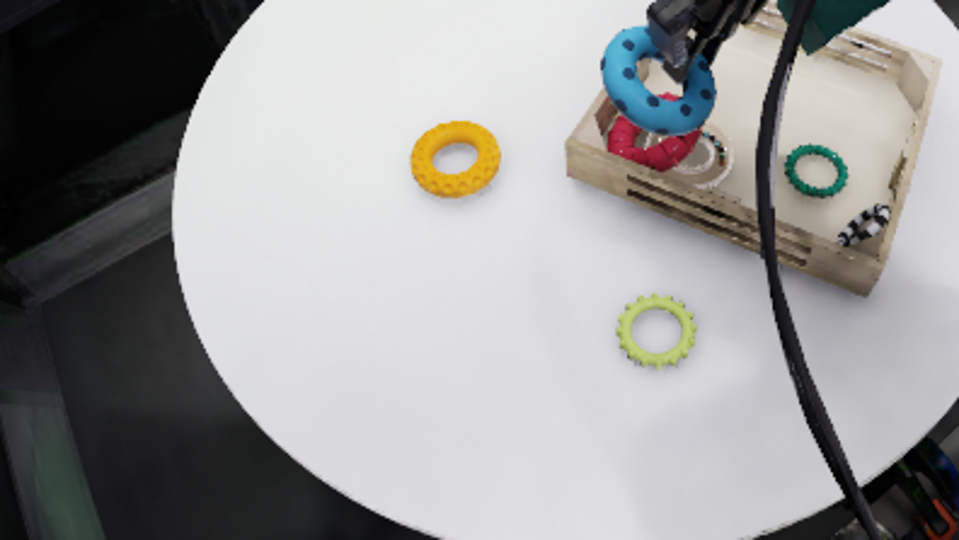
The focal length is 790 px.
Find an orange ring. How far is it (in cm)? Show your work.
Position in the image: (480, 168)
Endpoints: (409, 159), (500, 159)
Apparent size = 500 − 409 = 91 px
True size ≈ 8.7 cm
Depth = focal length × true size / apparent size = 790 × 8.7 / 91 = 75.5 cm
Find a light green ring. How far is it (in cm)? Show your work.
Position in the image: (659, 303)
Endpoints: (620, 325), (694, 337)
Apparent size = √((694 − 620)² + (337 − 325)²) = 75 px
True size ≈ 6.2 cm
Depth = focal length × true size / apparent size = 790 × 6.2 / 75 = 65.3 cm
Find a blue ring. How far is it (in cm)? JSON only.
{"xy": [676, 112], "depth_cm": 57.9}
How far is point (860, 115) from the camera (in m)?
0.783
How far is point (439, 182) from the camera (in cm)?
71.9
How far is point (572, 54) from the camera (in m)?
0.847
